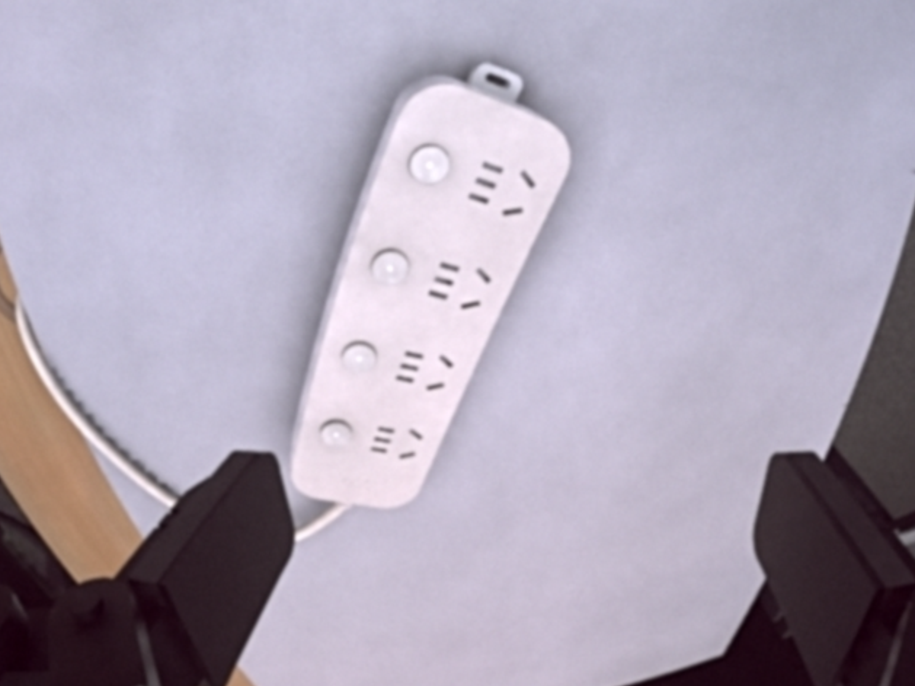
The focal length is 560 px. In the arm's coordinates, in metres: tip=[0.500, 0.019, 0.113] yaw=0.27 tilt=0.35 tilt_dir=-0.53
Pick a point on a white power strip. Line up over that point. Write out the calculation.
White power strip: pixel (435, 227)
Spot straight below the gripper: (441, 223)
Error right in the picture ≈ -0.001 m
Error up in the picture ≈ -0.002 m
Picture right, in the arm's axes = (cos(yaw), sin(yaw)) = (cos(0.27), sin(0.27)) = (0.964, 0.267)
Picture up, in the arm's axes = (-sin(yaw), cos(yaw)) = (-0.267, 0.964)
Move = error right · picture right + error up · picture up = -0.001 · (0.964, 0.267) + (-0.002) · (-0.267, 0.964) = (0.000, -0.002) m
Target = tip + move = (0.500, 0.019) + (0.000, -0.002) = (0.500, 0.017) m
Length of the move = √(0.000² + (-0.002)²) = 0.002 m
Lined up to begin with (within 0.02 m)? 0.002 < 0.02, so yes
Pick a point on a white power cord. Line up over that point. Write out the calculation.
White power cord: pixel (127, 466)
Spot straight below the gripper: (441, 223)
Error right in the picture ≈ -0.191 m
Error up in the picture ≈ -0.116 m
Picture right, in the arm's axes = (cos(yaw), sin(yaw)) = (cos(0.27), sin(0.27)) = (0.964, 0.267)
Picture up, in the arm's axes = (-sin(yaw), cos(yaw)) = (-0.267, 0.964)
Move = error right · picture right + error up · picture up = -0.191 · (0.964, 0.267) + (-0.116) · (-0.267, 0.964) = (-0.153, -0.163) m
Target = tip + move = (0.500, 0.019) + (-0.153, -0.163) = (0.347, -0.144) m
Length of the move = √((-0.153)² + (-0.163)²) = 0.224 m
Lined up to begin with (within 0.02 m)? 0.224 ≥ 0.02, so no
